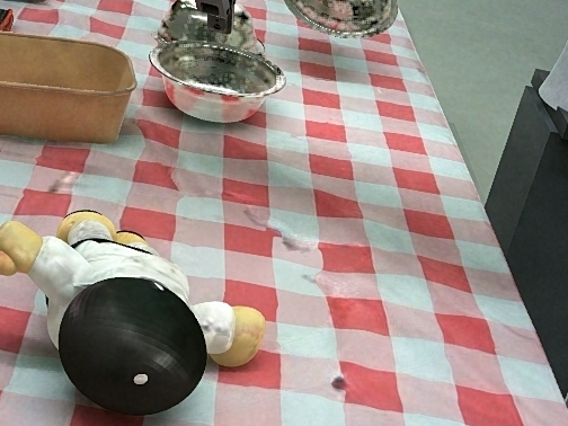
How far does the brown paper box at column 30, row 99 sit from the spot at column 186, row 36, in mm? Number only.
309

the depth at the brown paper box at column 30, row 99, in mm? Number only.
849

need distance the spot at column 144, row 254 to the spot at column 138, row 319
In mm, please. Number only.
90

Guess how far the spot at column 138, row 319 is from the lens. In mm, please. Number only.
558

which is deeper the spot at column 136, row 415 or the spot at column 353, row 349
spot at column 353, row 349

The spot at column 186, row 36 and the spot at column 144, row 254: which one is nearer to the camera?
spot at column 144, row 254

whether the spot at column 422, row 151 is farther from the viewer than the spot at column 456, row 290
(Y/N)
Y

